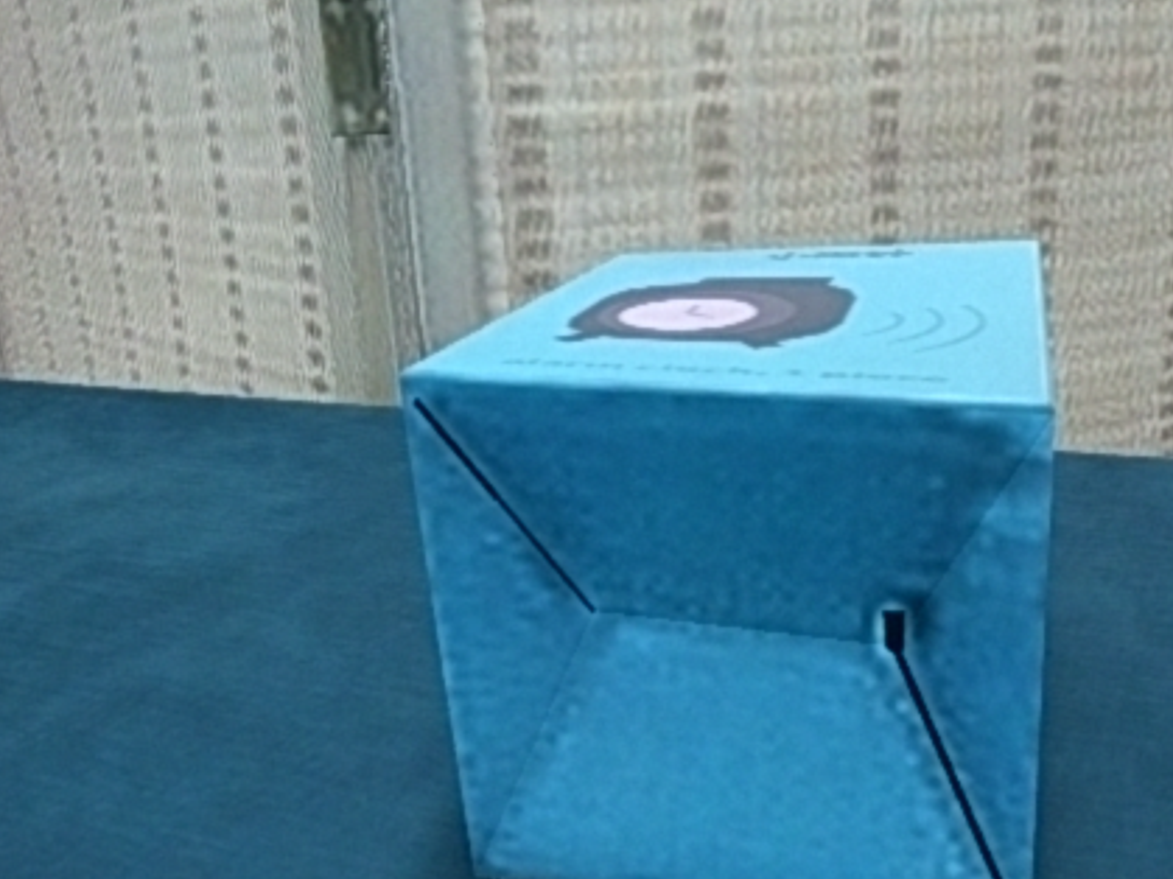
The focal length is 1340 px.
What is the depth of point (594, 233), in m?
0.470
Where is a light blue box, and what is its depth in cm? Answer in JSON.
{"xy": [729, 692], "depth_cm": 16.4}
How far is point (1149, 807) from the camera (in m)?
0.185
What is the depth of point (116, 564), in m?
0.310
